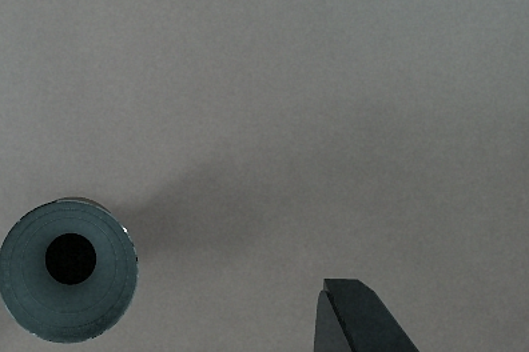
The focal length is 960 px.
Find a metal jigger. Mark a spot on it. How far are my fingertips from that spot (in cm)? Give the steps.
Where the fingertips would meet: pixel (41, 298), depth ≈ 16.0 cm
Metal jigger: pixel (64, 298), depth ≈ 35.1 cm
Forward = object depth - fingertip depth = 35.1 - 16.0 = 19.1 cm
Right of the fingertips ≈ -1.0 cm
Down from the fingertips ≈ 4.2 cm
Total distance = sqrt(forward^2 + right^2 + down^2) = sqrt(19.1^2 + (-1.0)^2 + 4.2^2) = 19.6 cm
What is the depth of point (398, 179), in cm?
44.1
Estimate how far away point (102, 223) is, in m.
0.33
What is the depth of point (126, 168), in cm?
43.5
